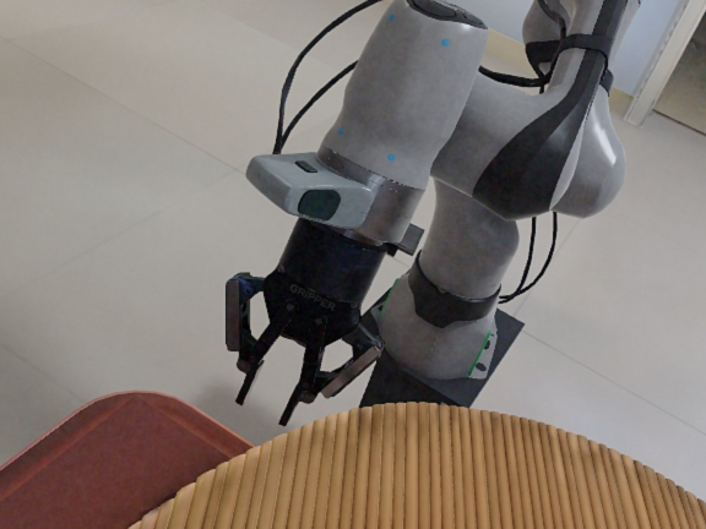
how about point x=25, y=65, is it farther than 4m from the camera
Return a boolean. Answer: false
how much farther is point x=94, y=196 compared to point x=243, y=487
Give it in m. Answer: roughly 1.38m
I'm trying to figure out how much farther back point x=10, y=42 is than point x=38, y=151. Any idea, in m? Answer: roughly 0.37m
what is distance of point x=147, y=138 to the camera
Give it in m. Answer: roughly 2.03m
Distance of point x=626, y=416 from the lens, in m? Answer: roughly 1.66m
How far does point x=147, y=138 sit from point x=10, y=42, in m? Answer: roughly 0.57m
